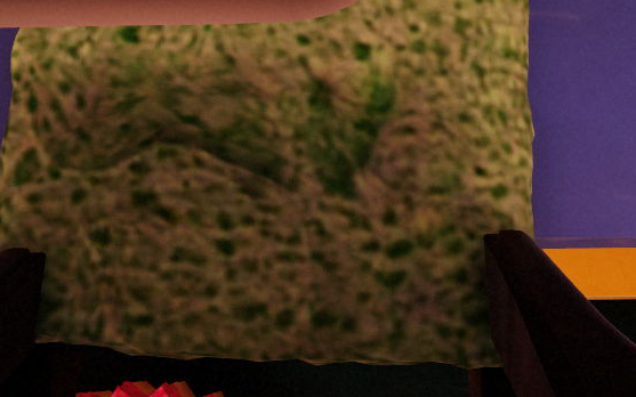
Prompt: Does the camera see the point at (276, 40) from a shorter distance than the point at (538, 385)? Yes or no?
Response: No.

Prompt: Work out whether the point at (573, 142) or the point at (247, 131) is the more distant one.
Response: point at (573, 142)

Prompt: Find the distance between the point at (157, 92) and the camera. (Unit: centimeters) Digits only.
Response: 10.3

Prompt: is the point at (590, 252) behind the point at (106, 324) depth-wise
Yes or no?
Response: Yes.

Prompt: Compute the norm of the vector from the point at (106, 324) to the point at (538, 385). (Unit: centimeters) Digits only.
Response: 5.2

